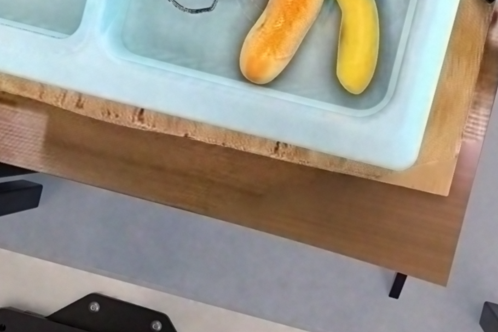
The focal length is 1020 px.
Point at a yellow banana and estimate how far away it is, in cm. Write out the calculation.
Location: (365, 19)
Opposite edges: (339, 35), (379, 32)
Apparent span = sqrt((379 - 339)**2 + (35 - 32)**2) = 40 px
Real span ~ 2.7 cm
Distance = focal length * real span / apparent span = 1020 * 2.7 / 40 = 68.8 cm
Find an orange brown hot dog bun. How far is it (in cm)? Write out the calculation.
Location: (288, 13)
Opposite edges: (266, 7), (307, 30)
Apparent span = sqrt((307 - 266)**2 + (30 - 7)**2) = 47 px
Real span ~ 3.3 cm
Distance = focal length * real span / apparent span = 1020 * 3.3 / 47 = 71.6 cm
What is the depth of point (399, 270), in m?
0.74
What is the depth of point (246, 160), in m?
0.75
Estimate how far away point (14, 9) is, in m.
0.73
